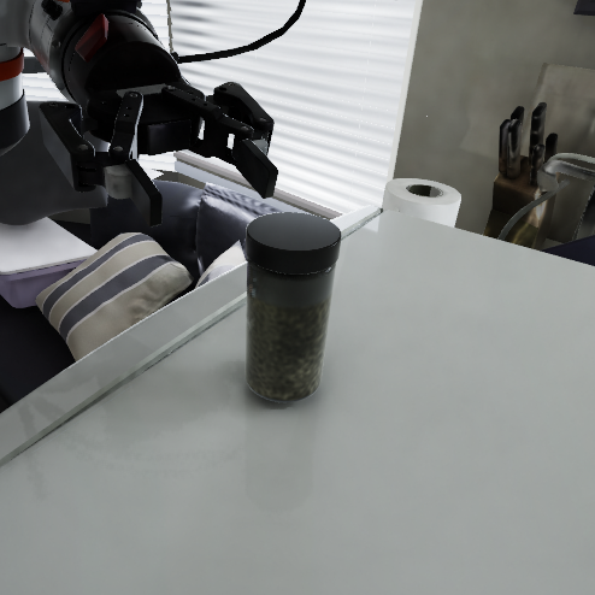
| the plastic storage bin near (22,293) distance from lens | 1.617 metres |
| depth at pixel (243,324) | 0.326 metres |
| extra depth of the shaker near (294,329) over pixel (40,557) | 0.051 metres |
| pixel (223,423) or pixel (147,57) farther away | Pixel (147,57) |
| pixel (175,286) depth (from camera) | 1.523 metres |
